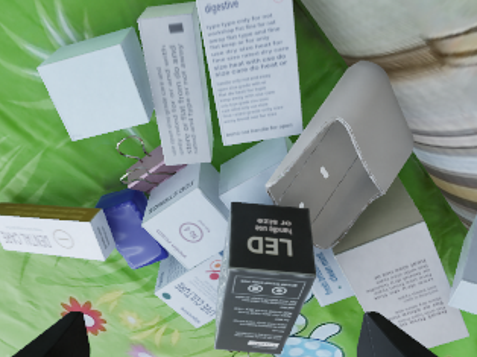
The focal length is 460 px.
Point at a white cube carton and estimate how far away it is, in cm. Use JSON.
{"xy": [104, 78], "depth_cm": 20.9}
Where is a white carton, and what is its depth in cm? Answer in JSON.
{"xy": [265, 72], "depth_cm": 19.7}
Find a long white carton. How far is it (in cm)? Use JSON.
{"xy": [175, 102], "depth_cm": 22.1}
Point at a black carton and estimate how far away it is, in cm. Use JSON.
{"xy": [259, 249], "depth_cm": 19.7}
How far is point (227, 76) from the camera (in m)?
0.20
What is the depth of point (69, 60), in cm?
20.5
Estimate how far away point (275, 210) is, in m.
0.21
